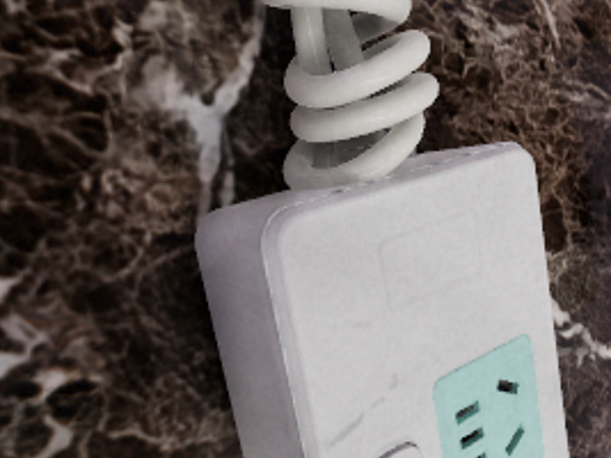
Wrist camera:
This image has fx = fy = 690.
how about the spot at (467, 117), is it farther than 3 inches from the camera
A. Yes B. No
A.
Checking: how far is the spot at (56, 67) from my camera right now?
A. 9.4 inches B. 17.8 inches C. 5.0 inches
C.
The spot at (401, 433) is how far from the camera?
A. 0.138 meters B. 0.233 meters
A.
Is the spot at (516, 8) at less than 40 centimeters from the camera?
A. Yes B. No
A.
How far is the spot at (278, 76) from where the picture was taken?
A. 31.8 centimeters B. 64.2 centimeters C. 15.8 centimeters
C.
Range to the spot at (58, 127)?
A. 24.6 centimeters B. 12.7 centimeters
B.
